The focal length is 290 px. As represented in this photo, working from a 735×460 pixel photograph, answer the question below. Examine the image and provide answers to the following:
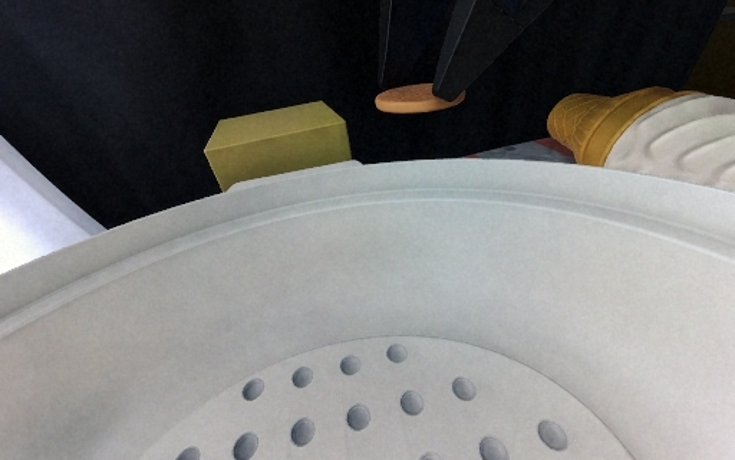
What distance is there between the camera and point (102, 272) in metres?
0.091

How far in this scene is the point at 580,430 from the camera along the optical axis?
7.3cm

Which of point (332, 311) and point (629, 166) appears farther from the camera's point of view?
point (629, 166)

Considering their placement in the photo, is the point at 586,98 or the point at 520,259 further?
the point at 586,98

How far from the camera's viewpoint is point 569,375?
0.086 m

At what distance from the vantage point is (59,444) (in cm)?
8.1

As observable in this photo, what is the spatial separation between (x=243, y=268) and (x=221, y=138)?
0.061 metres

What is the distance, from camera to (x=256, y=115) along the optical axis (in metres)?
0.160

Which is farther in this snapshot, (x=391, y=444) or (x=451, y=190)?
(x=451, y=190)

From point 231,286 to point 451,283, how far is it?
0.084 m

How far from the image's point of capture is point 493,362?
0.090 metres

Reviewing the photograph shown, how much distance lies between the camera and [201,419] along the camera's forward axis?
3.43 inches

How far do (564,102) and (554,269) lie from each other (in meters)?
0.146

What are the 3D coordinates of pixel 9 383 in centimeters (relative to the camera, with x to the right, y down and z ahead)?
(-9.6, 4.1, 7.6)

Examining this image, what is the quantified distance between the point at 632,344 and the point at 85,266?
0.542ft

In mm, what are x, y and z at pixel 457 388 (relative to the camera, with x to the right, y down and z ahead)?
(27, 48, 86)

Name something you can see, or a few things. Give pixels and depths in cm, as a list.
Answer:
- flat round brown cookie (411, 95): 13.4 cm

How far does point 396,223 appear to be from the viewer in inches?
4.31
